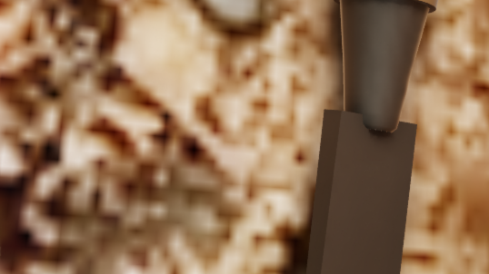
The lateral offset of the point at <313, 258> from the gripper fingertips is 1.6cm right.
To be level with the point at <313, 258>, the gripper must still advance 6.2cm.
